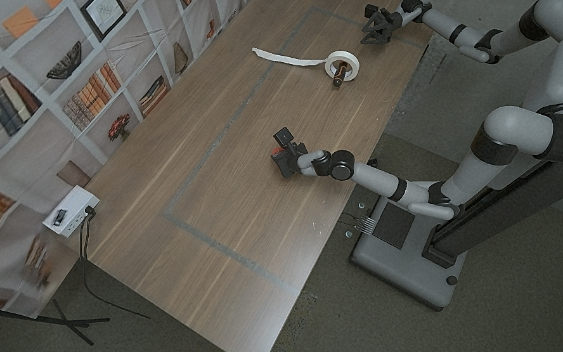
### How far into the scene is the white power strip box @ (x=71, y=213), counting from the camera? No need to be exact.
40 inches

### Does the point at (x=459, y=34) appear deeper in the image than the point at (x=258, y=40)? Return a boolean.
false

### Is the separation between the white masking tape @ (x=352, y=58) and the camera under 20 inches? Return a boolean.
false

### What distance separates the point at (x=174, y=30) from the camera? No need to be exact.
45 inches

